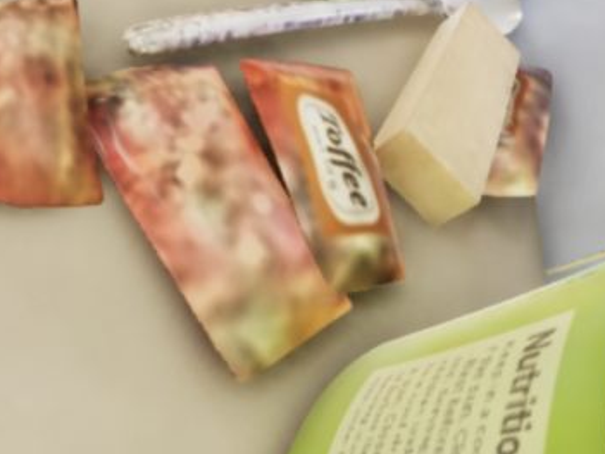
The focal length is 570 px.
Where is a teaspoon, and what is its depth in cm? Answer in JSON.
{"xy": [502, 6], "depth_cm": 19.8}
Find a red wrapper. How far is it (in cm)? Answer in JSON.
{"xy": [233, 245], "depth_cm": 9.4}
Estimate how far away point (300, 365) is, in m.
0.099
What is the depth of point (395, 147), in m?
0.123
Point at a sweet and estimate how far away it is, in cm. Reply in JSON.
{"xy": [302, 99], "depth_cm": 11.5}
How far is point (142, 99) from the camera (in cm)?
10.1
